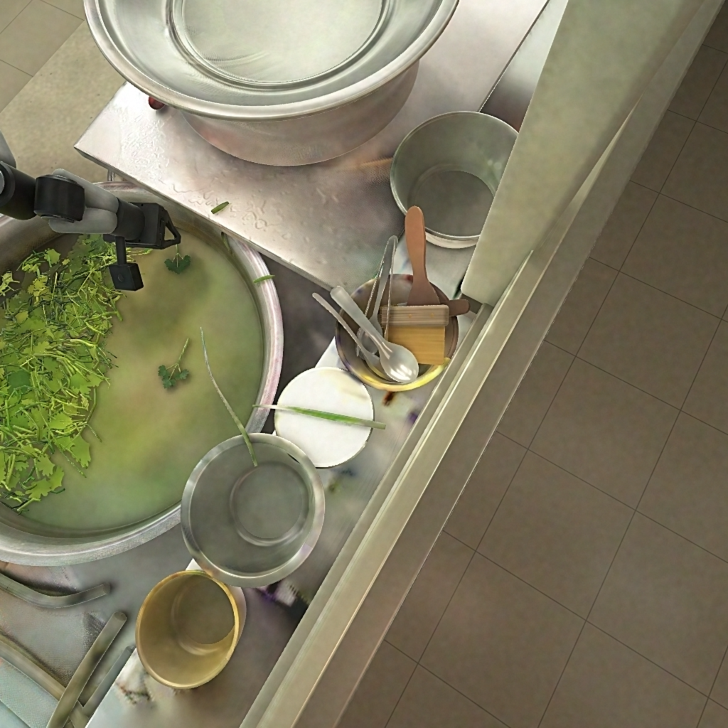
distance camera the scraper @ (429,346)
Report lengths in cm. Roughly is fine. about 58cm
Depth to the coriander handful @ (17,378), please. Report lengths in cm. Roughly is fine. about 76cm
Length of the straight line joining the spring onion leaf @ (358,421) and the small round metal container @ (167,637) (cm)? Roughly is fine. about 38cm
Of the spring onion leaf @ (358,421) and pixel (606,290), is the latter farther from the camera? yes
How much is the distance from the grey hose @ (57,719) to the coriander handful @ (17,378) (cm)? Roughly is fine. about 57cm
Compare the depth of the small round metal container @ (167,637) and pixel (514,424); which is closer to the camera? the small round metal container @ (167,637)
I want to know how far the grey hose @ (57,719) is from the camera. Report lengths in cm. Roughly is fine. about 70cm
